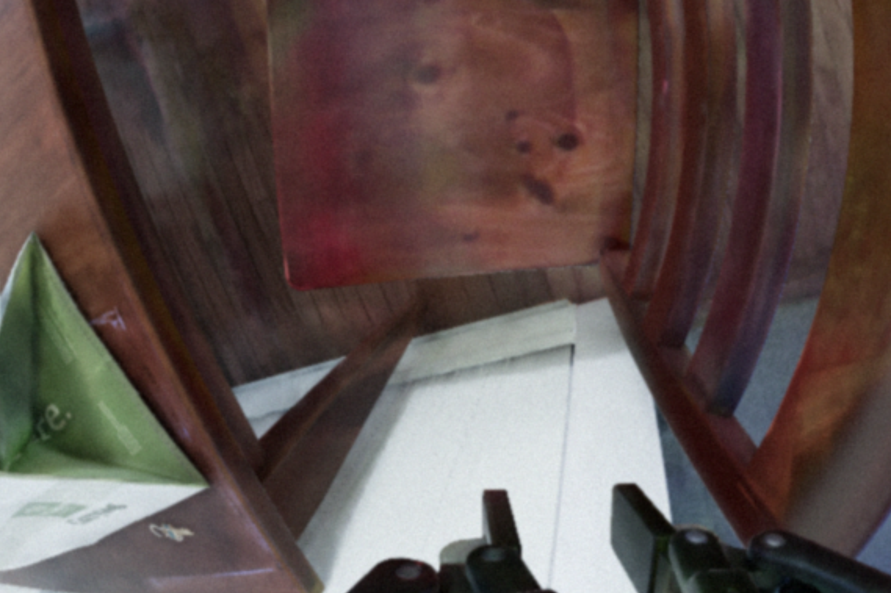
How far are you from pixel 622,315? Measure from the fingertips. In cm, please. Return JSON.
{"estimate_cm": 37}
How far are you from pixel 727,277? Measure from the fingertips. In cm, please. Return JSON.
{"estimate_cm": 22}
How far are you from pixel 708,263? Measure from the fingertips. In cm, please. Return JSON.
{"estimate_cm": 28}
